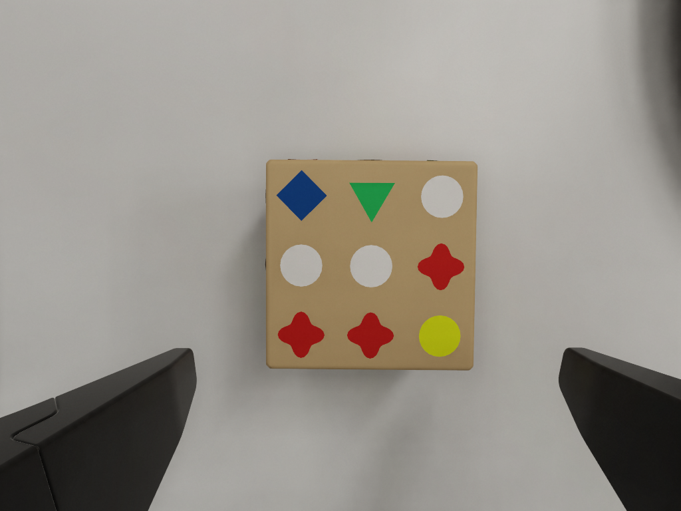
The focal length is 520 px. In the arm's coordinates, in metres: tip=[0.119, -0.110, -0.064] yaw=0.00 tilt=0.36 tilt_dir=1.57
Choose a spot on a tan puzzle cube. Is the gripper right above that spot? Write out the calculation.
Tan puzzle cube: pixel (401, 262)
Spot straight below the gripper: (373, 345)
Error right in the image ≈ 0.007 m
Error up in the image ≈ 0.022 m
Image right, in the arm's axes = (cos(yaw), sin(yaw)) = (cos(0.00), sin(0.00)) = (1.000, 0.000)
Image up, in the arm's axes = (-sin(yaw), cos(yaw)) = (0.000, 1.000)
Move = error right × image right + error up × image up = 0.007 × (1.000, 0.000) + 0.022 × (0.000, 1.000) = (0.007, 0.022) m
Goal = tip + move = (0.119, -0.110) + (0.007, 0.022) = (0.126, -0.088) m
Distance to move = √(0.007² + 0.022²) = 0.023 m
Lined up (within 0.02 m)? 0.023 ≥ 0.02, so no
